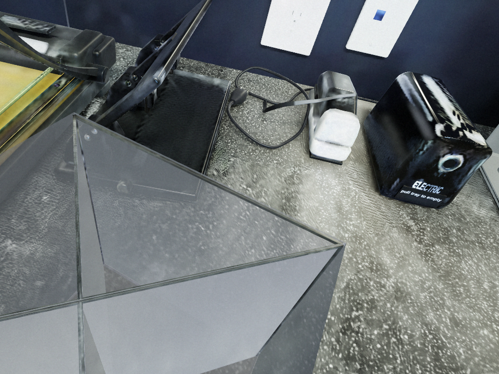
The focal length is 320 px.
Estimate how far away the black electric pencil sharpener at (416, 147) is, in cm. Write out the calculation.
Real span ≈ 14.2 cm
Edge pixels: (379, 192), (456, 101)
Span in pixels = √((456 - 379)² + (192 - 101)²) = 119 px
Distance = focal length · real span / span in pixels = 320 · 14.2 / 119 = 38.2 cm
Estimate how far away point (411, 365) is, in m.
0.261
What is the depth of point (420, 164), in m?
0.354
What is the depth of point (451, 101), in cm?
39.1
